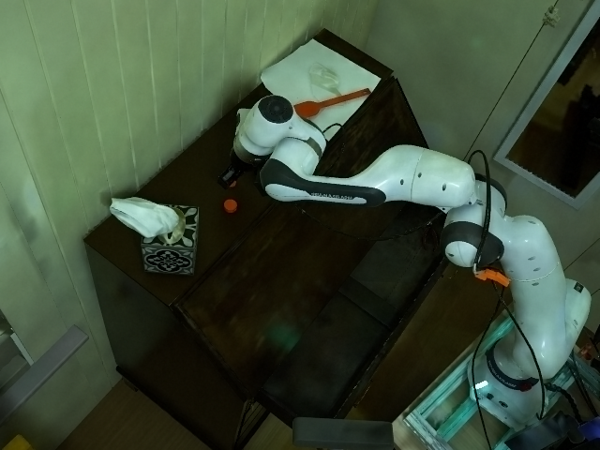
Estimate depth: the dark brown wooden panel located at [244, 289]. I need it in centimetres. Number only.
155
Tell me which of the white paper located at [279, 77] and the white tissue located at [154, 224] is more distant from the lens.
white paper
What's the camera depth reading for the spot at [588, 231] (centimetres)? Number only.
242
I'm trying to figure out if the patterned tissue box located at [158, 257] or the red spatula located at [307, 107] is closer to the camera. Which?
patterned tissue box
